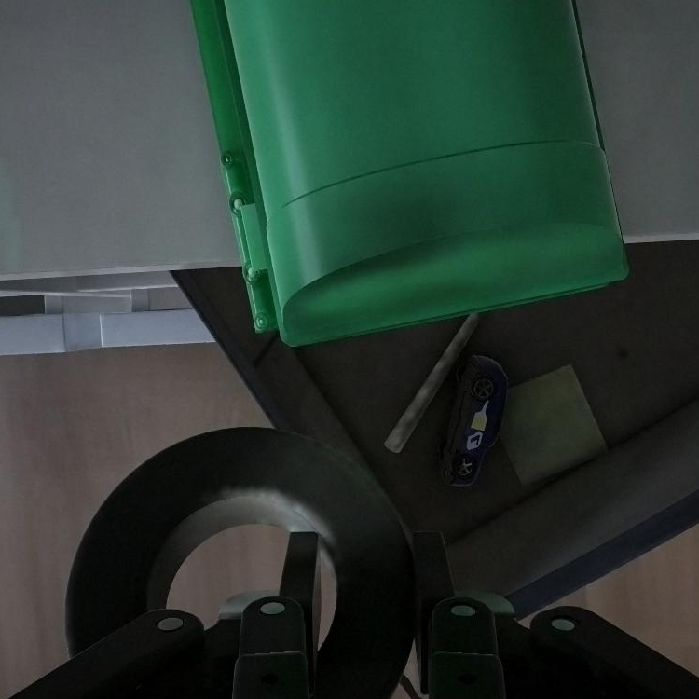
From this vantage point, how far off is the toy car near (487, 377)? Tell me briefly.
Depth: 42.7 centimeters.
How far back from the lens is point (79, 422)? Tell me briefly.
Maybe 89.7 centimeters.
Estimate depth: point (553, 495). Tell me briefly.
That's 45.1 centimeters.
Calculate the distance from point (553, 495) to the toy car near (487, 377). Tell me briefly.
About 7.8 centimeters apart.
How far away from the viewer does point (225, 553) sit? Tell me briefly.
Its depth is about 89.0 centimeters.
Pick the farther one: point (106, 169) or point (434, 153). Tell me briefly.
Point (106, 169) is the farther one.
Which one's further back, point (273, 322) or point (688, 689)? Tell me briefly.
Point (273, 322) is further.
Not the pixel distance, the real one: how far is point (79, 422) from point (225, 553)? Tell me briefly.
approx 20.6 centimeters
